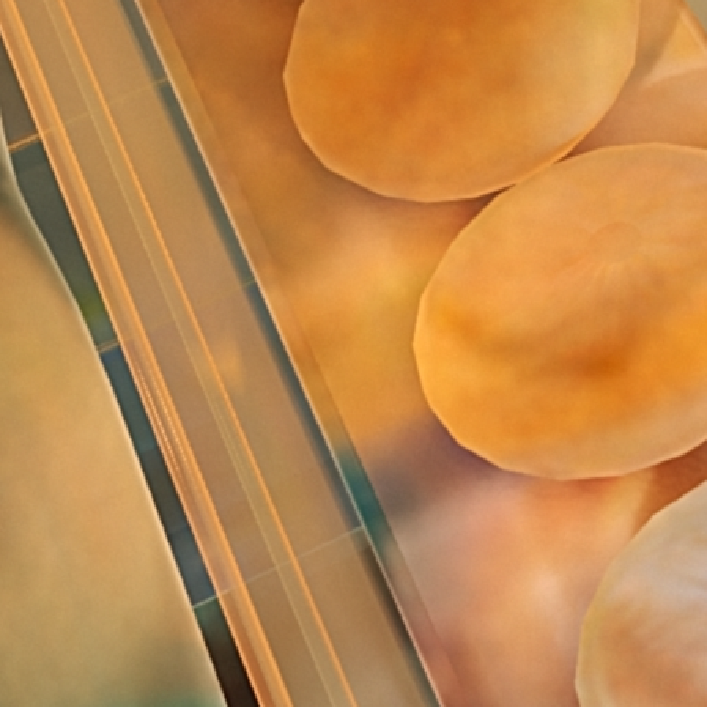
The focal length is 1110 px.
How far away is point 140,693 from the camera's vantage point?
0.14 metres

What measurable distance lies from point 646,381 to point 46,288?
0.09 m

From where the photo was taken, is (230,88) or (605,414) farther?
(230,88)

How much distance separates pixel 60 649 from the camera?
0.426ft

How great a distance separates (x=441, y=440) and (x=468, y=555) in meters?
0.02

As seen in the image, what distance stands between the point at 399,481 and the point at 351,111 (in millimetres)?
55

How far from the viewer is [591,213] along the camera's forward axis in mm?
131

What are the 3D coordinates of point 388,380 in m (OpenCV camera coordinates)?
(0.006, 0.004, 0.174)

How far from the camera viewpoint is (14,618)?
12.8 cm

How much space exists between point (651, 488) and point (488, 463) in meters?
0.02

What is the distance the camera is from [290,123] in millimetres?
194

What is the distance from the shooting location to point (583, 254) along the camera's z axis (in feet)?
0.42

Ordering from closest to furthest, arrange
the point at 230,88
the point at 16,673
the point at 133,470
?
the point at 16,673, the point at 133,470, the point at 230,88

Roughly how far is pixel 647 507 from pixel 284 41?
0.10 metres

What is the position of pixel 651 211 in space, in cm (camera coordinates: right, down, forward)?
(3.6, -1.7, 13.0)

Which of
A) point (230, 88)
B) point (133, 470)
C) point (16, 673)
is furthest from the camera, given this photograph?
point (230, 88)

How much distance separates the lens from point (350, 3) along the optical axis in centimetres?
15.1

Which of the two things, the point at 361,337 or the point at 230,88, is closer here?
the point at 361,337

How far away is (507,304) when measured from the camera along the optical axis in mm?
132

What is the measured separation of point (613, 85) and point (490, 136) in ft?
0.07

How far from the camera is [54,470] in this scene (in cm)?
14.5

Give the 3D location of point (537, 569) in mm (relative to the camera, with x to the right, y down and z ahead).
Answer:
(27, 31, 159)
